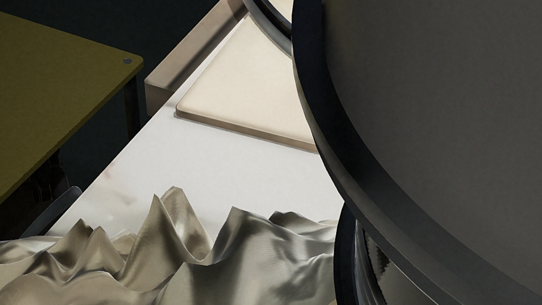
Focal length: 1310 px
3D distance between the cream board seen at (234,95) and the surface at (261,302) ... 35.4 centimetres
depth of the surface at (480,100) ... 35.2 centimetres
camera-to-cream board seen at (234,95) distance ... 97.3 centimetres
